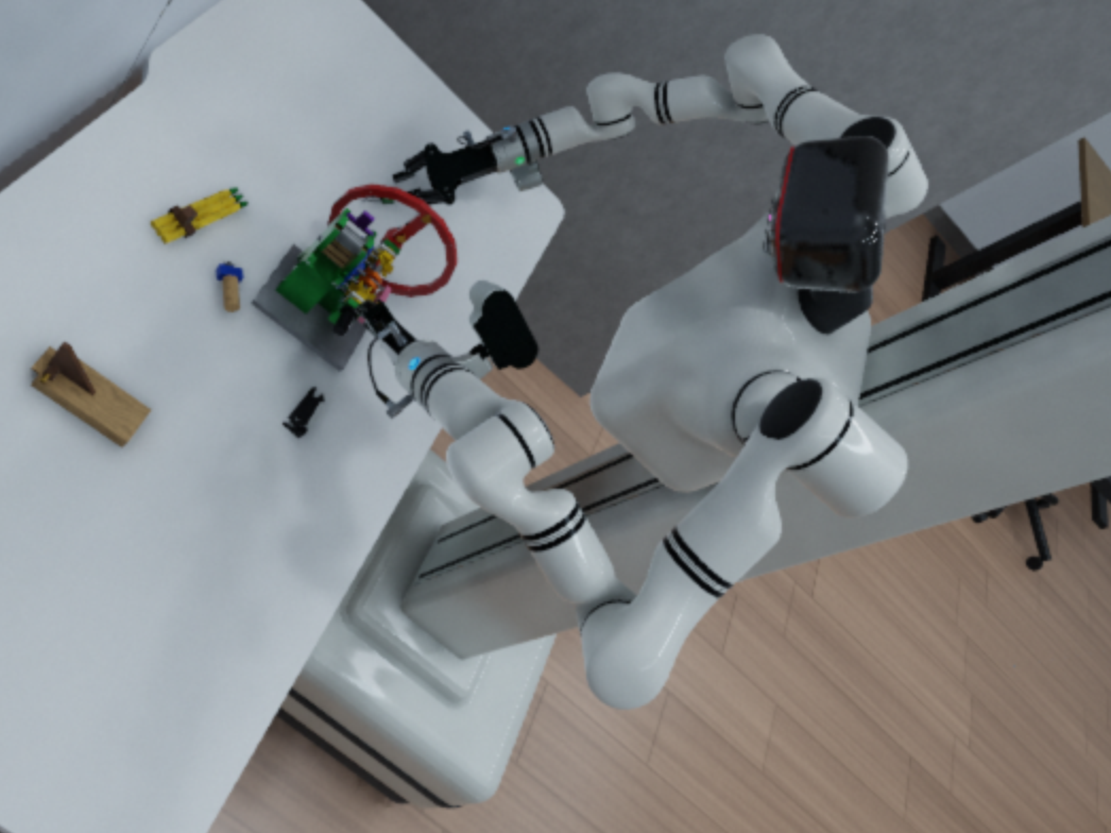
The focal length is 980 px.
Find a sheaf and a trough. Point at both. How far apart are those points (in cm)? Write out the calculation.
Sheaf: at (166, 228), depth ≈ 117.8 cm
Trough: at (86, 383), depth ≈ 102.1 cm
Offset across the image ≈ 18.5 cm
Depth offset = 117.8 - 102.1 = 15.7 cm
Distance = √(offset across the image² + depth offset²) = √(18.5² + 15.7²) = 24.3 cm
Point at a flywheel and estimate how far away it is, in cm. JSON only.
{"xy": [425, 211], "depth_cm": 120.8}
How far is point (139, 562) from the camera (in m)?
1.02
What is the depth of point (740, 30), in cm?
179.9
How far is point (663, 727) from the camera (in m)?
2.37
